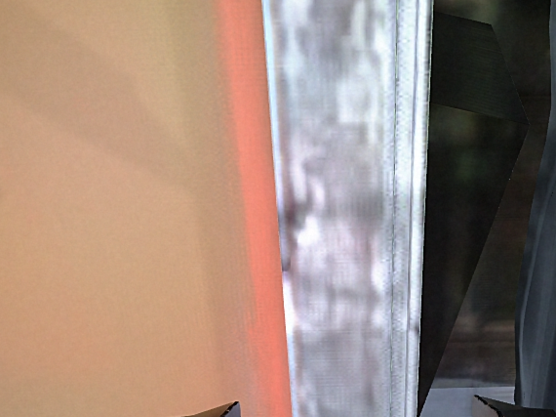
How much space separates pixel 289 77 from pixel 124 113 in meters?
0.06

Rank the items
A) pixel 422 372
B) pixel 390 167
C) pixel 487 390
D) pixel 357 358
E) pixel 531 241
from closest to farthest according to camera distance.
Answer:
pixel 390 167 < pixel 357 358 < pixel 531 241 < pixel 422 372 < pixel 487 390

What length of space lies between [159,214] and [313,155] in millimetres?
64

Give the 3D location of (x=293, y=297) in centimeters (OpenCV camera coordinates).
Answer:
(0.4, 2.6, 26.1)

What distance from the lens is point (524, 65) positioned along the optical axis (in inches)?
37.36

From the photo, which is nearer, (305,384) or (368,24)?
(368,24)

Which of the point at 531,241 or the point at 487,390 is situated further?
the point at 487,390

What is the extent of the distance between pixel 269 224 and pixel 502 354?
991 millimetres

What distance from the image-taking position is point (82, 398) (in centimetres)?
32.3

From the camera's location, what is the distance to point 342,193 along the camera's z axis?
0.24 meters

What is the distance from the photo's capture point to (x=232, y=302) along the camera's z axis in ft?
0.96

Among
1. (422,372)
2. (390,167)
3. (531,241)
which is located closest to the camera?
(390,167)

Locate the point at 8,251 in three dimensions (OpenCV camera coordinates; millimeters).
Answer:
(-85, 14, 285)

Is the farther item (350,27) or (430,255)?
(430,255)

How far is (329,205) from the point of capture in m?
0.24

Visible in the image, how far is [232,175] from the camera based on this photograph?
0.27 meters

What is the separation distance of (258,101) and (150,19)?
37 millimetres

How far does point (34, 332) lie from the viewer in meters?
0.30

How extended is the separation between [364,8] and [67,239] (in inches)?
4.99

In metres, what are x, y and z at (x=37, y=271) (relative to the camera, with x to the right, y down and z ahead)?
(-0.077, 0.020, 0.290)

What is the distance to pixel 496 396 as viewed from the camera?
5.357 ft

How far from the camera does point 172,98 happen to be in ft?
0.82

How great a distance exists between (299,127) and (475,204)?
596mm
